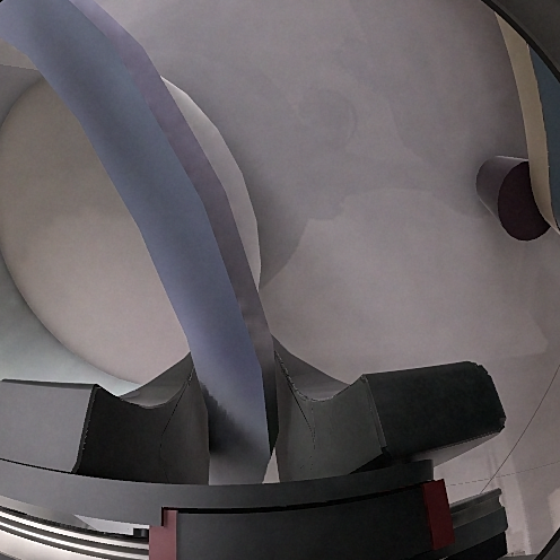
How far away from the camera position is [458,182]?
183 millimetres

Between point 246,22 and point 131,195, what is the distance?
16.5cm

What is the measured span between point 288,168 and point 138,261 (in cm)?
12.0

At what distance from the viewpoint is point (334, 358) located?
0.895ft

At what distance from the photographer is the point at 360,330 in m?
0.25

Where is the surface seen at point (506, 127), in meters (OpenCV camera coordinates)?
(0.152, -0.104, 0.157)

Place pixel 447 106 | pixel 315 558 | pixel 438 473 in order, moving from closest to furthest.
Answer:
pixel 315 558, pixel 447 106, pixel 438 473

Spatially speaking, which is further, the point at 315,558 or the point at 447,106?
the point at 447,106

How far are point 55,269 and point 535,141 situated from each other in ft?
1.16

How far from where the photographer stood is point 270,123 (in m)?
0.18

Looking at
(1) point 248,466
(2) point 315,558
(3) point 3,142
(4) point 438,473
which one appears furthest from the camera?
(4) point 438,473

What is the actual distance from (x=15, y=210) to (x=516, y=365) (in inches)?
19.88

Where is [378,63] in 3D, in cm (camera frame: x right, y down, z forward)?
(6.2, -13.1, 15.5)

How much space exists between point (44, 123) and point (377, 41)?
23.2 centimetres

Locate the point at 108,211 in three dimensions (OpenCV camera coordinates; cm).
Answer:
(-11.6, -5.0, 19.2)

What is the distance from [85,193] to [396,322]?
258mm

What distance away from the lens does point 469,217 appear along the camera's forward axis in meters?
0.19

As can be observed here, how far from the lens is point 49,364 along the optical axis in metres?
0.27

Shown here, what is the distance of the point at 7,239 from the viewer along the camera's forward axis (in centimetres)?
23.6

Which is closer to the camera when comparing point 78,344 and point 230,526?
point 230,526

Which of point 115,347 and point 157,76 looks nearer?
point 157,76

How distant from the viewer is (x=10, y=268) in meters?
0.26

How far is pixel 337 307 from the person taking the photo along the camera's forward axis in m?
0.25
